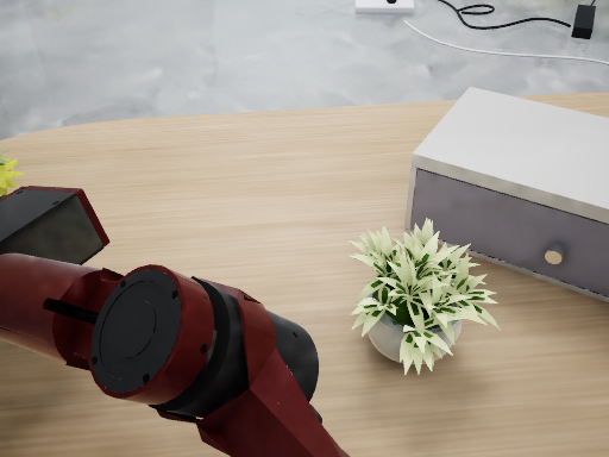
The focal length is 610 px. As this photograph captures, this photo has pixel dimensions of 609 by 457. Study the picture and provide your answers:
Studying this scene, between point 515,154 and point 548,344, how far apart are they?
0.485 feet

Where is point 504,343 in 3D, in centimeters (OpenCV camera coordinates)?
(14.3, 8.2, 43.1)

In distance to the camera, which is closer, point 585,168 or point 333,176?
point 585,168

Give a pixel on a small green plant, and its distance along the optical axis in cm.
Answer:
(415,319), 38.2 cm

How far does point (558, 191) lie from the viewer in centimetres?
43.6

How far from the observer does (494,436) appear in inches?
14.75

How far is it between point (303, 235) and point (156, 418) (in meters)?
0.205

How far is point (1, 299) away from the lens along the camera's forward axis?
11.54 inches

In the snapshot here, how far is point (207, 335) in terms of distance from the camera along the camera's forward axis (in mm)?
250

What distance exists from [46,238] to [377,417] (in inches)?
9.24

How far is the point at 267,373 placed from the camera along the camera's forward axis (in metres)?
0.265

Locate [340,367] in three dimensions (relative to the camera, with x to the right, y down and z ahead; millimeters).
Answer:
(25, 96, 418)

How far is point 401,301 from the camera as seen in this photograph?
0.396 metres

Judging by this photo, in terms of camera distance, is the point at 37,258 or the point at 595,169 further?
the point at 595,169

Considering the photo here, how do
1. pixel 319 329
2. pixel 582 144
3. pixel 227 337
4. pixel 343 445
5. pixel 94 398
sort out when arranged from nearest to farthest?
pixel 227 337, pixel 343 445, pixel 94 398, pixel 319 329, pixel 582 144

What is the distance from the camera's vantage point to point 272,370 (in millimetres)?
268

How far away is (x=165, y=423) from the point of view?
386 mm

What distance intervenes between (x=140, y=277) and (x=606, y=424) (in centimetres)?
30.3
